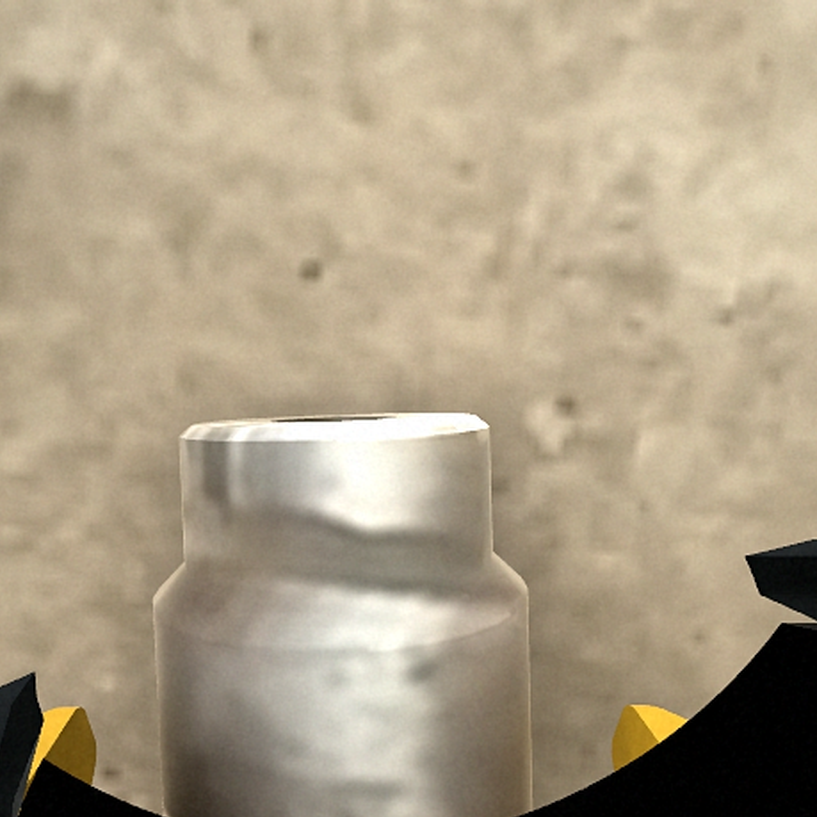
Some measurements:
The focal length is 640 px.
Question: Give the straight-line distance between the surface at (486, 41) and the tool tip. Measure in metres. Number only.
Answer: 0.132

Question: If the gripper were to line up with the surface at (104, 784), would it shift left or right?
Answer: left

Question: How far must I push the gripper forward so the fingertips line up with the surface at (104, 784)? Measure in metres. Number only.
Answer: 0.018

